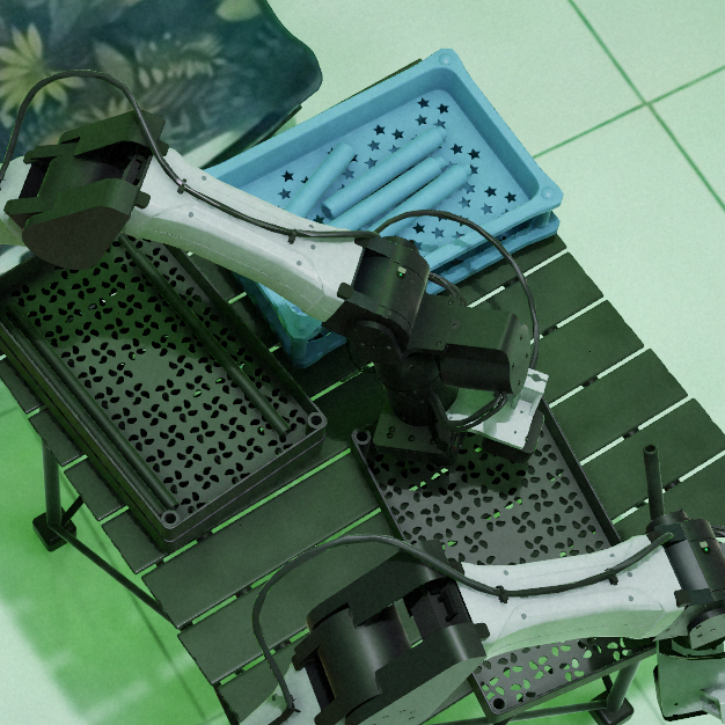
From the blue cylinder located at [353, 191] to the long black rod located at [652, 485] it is 0.43m.
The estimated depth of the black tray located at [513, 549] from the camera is 2.31m.
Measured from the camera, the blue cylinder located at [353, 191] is 2.39m away.
